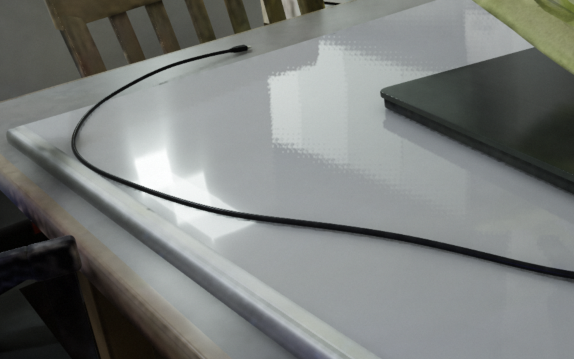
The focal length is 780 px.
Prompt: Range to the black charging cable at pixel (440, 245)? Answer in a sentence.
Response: The distance between the camera and the black charging cable at pixel (440, 245) comes out to 42.3 centimeters.

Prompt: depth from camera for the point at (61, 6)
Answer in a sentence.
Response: The distance between the camera and the point at (61, 6) comes out to 100.4 centimeters.

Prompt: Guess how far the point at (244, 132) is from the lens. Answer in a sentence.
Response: The picture puts the point at (244, 132) at a depth of 64.9 centimeters.

